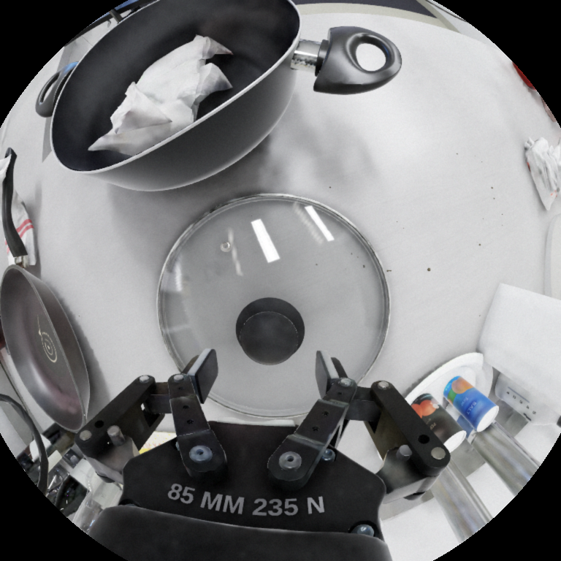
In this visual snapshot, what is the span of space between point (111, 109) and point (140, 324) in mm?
286

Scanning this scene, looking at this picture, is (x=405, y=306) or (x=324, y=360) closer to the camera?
(x=324, y=360)

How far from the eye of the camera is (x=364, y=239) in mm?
197

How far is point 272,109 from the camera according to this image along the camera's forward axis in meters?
0.132

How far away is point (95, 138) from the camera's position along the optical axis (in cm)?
15.5

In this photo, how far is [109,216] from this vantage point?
0.676 feet

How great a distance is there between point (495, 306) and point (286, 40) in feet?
1.377

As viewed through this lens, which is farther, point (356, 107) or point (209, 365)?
point (356, 107)

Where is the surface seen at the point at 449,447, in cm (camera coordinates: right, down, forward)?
(20.2, 19.9, 15.2)

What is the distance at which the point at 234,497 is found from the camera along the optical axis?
1.53 inches

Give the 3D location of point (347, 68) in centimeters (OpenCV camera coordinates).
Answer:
(4.1, -13.1, 8.6)

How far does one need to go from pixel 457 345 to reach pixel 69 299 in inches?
22.36

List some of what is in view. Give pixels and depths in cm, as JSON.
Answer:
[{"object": "dark frying pan", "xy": [55, 370], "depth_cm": 23.5}, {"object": "crumpled white cloth", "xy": [189, 79], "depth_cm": 13.7}, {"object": "tall cylindrical container", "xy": [451, 462], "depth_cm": 16.1}]

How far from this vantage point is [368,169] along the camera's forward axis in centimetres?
19.8

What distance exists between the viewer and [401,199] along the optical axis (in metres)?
0.202

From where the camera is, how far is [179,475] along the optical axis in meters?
0.043

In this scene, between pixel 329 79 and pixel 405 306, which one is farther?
pixel 405 306

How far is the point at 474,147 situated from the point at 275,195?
0.305 meters
